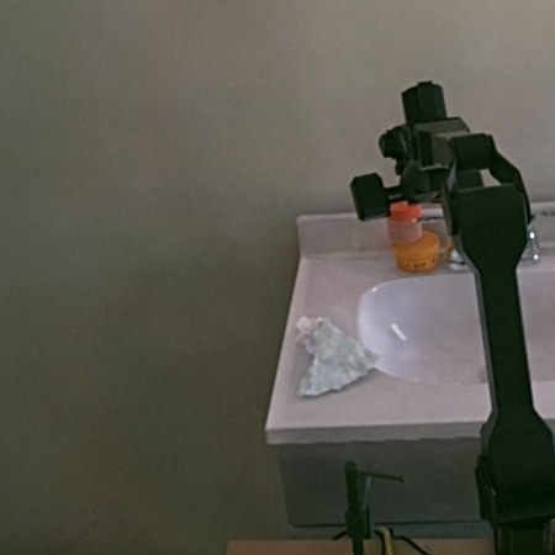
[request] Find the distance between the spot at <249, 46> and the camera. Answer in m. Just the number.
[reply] 1.48
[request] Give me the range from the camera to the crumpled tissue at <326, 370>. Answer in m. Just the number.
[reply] 1.29
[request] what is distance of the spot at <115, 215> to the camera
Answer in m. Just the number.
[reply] 1.65
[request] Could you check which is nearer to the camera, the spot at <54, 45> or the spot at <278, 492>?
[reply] spot at <54, 45>
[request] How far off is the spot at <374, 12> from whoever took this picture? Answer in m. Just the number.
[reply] 1.43
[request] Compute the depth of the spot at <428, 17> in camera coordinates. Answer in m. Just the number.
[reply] 1.43
